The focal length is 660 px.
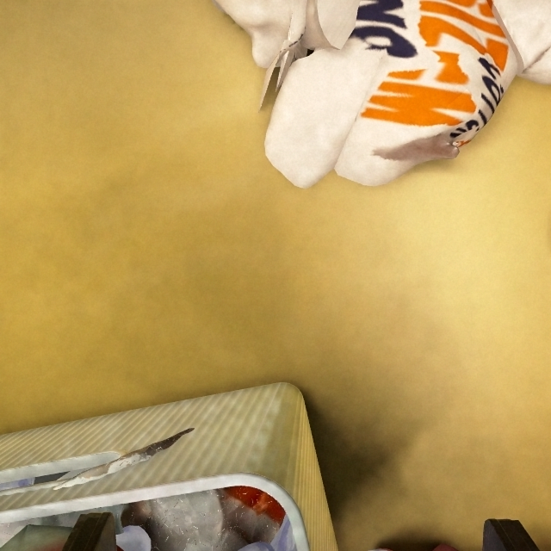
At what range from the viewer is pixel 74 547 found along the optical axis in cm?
13.6

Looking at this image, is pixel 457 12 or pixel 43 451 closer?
pixel 457 12

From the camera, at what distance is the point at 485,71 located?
1.162 feet

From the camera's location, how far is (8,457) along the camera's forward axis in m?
0.385

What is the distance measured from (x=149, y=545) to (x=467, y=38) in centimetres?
30.7

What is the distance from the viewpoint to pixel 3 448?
41.0 centimetres

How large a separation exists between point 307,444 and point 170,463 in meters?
0.102

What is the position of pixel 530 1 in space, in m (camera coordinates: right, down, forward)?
(0.137, -0.147, 0.353)

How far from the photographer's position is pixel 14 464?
36.7cm

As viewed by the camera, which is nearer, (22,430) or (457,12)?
(457,12)

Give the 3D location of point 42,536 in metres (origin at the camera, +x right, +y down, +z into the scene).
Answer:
(-0.093, 0.104, 0.263)

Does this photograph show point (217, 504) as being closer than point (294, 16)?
Yes

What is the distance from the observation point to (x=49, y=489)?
30.8cm

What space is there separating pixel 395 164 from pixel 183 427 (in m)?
0.193

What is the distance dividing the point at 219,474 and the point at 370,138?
0.207 metres

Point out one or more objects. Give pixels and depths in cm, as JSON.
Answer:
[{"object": "white basket", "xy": [273, 436], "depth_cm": 32.3}]

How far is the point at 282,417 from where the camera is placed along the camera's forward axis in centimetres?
35.6

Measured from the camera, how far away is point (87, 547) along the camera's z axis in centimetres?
13.6
